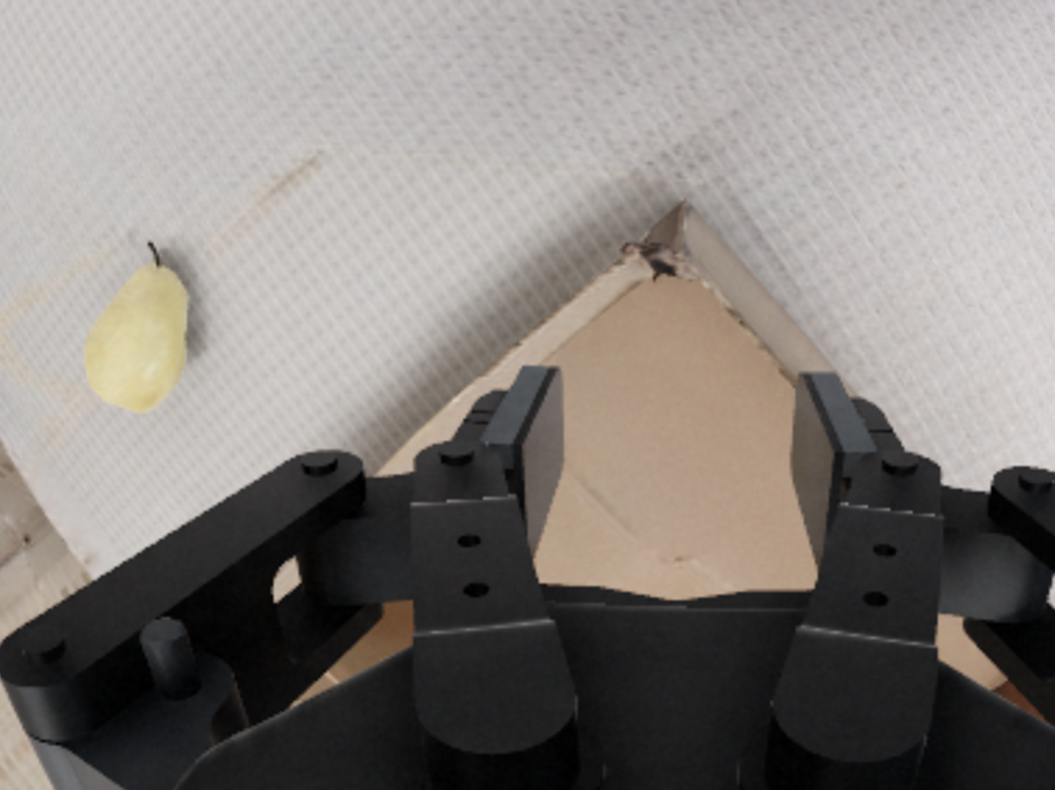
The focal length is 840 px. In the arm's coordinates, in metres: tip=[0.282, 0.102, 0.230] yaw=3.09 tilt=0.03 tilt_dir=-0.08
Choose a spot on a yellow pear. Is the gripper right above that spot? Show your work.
Yellow pear: at (129, 325)
Spot straight below the gripper: (692, 265)
Gap right in the image ≈ -0.280 m
Gap up in the image ≈ -0.052 m
Image right, in the arm's axes = (cos(yaw), sin(yaw)) = (cos(3.09), sin(3.09)) = (-0.999, 0.052)
Image up, in the arm's axes = (-sin(yaw), cos(yaw)) = (-0.052, -0.999)
Move = gap right × image right + gap up × image up = -0.280 × (-0.999, 0.052) + (-0.052) × (-0.052, -0.999) = (0.282, 0.037) m
Target = tip + move = (0.282, 0.102) + (0.282, 0.037) = (0.564, 0.139) m
Distance to move = √(0.282² + 0.037²) = 0.284 m
Lined up (within 0.02 m)? 0.284 ≥ 0.02, so no
